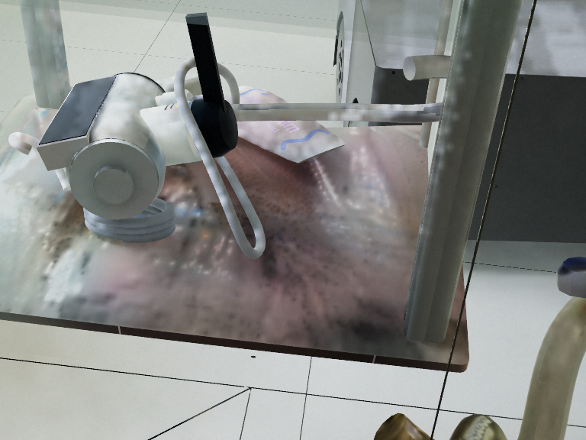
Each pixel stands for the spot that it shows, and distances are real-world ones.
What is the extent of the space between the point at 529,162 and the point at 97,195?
0.718m

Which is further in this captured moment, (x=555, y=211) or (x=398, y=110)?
(x=555, y=211)

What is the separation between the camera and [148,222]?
0.546 m

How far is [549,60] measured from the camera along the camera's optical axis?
1037mm

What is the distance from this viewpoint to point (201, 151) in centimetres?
51.7

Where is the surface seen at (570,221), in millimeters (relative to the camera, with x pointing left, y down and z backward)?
(-401, 2, -1137)

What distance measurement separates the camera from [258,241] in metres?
0.552

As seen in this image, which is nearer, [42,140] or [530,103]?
[42,140]

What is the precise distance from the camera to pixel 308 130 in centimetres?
64.6

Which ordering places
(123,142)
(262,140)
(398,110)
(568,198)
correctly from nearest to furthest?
(123,142) → (398,110) → (262,140) → (568,198)

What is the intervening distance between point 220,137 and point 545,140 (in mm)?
649

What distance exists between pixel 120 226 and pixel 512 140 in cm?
66.3

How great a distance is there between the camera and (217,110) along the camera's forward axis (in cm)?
53.6

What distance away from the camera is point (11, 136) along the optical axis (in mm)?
507

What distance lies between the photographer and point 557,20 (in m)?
1.154

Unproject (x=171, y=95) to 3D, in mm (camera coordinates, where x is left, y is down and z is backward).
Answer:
(90, -92, -591)

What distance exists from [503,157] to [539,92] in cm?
10.4
